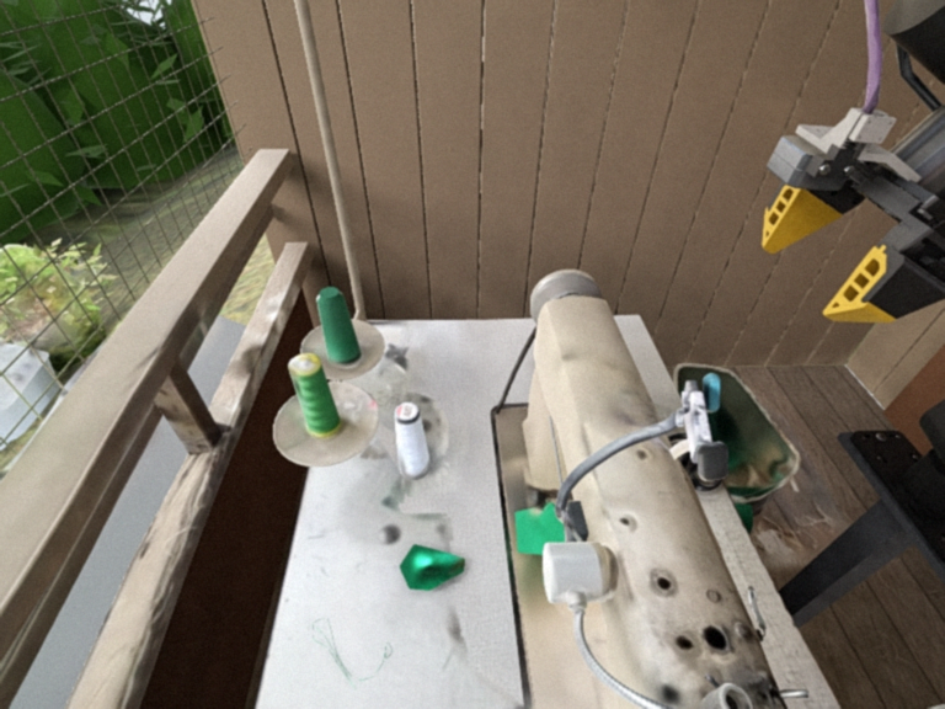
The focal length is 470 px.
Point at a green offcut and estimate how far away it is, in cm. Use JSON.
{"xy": [425, 559], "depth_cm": 53.5}
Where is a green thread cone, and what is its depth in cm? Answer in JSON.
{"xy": [342, 344], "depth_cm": 63.5}
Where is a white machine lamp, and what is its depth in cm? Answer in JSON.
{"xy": [592, 563], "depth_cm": 32.8}
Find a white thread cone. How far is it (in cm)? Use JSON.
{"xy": [409, 444], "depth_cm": 57.3}
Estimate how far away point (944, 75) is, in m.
0.307
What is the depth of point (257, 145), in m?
1.236
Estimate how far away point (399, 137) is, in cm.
123.1
